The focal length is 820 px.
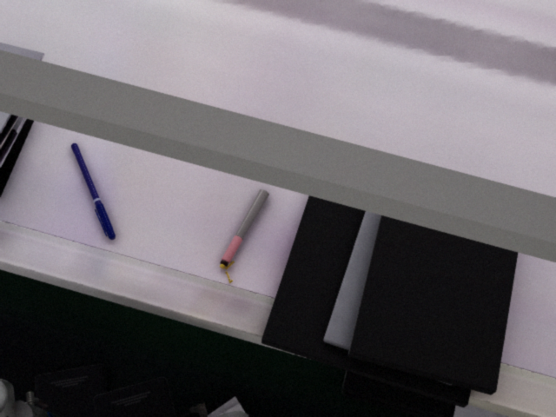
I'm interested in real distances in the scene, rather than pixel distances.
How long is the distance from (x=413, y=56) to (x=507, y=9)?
16.4 centimetres

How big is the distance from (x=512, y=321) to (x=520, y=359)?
0.046 metres

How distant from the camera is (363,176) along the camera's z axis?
0.431 meters

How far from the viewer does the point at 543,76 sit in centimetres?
115.0

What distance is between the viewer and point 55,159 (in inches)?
42.41

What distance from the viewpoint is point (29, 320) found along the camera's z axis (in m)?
1.479

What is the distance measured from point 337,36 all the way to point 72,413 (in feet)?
2.547

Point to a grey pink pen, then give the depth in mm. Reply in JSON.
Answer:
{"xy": [226, 257], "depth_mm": 1018}

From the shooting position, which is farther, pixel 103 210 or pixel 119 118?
pixel 103 210

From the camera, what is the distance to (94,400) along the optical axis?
4.339 feet

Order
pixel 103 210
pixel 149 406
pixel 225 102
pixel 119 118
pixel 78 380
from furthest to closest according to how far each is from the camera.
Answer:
pixel 78 380, pixel 149 406, pixel 225 102, pixel 103 210, pixel 119 118

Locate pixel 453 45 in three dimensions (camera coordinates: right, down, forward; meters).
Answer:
(0.248, -0.231, 1.167)

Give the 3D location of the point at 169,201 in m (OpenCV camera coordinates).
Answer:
(-0.139, -0.008, 1.058)

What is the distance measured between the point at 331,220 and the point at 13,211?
1.327 feet

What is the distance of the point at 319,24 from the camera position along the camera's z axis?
1174 millimetres

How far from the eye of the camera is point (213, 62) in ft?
3.752

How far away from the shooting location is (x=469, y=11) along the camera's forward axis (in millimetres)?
1191

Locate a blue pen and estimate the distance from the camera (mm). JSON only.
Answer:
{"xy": [97, 201], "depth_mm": 1044}
